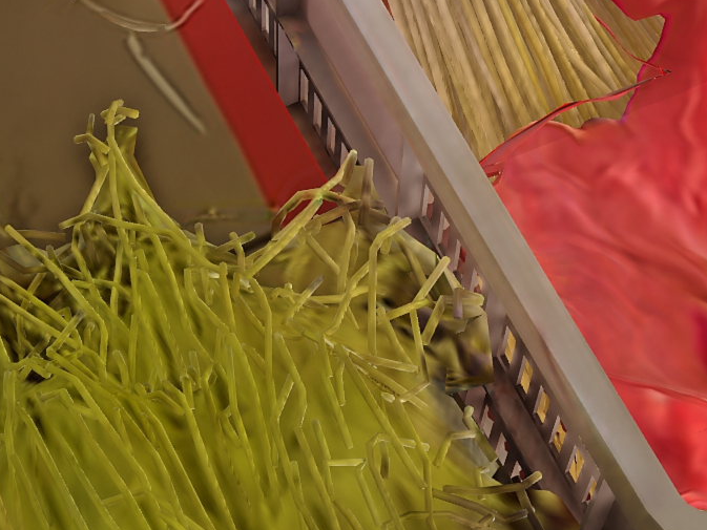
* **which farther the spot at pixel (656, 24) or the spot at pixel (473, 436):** the spot at pixel (656, 24)
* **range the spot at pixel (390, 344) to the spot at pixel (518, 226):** 23 cm
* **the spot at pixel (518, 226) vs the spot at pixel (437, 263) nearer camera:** the spot at pixel (437, 263)
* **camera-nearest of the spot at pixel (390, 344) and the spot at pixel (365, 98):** the spot at pixel (390, 344)
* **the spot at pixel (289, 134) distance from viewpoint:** 100 cm
